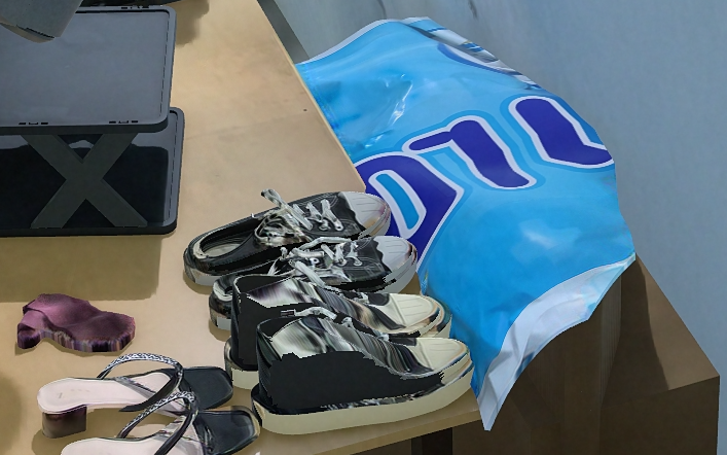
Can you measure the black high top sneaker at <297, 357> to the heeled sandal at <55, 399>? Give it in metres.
0.30
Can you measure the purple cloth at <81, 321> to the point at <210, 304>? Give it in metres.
0.16
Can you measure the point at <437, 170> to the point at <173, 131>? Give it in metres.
0.36
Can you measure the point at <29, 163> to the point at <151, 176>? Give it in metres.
0.16
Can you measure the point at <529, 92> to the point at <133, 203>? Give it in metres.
0.56
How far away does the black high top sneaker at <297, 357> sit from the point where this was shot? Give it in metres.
4.35
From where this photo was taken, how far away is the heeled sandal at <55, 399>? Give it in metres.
4.41
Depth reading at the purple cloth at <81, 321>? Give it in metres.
4.56
